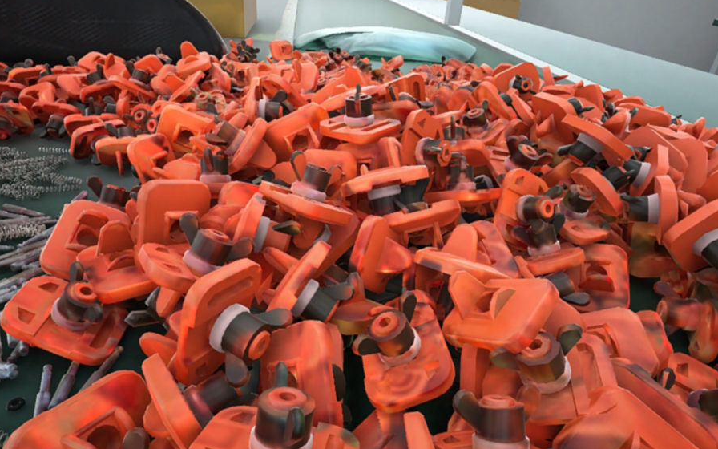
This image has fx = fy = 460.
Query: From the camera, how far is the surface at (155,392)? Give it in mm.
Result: I'd estimate 108 mm.
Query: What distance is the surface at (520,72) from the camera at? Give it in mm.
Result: The depth is 342 mm.
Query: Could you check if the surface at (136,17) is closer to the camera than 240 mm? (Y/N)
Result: N
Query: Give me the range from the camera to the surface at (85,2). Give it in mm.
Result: That's 473 mm.
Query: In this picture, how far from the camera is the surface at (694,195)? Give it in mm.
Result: The depth is 204 mm.
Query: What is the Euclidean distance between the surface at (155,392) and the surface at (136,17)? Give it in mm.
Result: Around 504 mm, point to point.
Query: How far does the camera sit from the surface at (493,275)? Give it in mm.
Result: Approximately 160 mm.
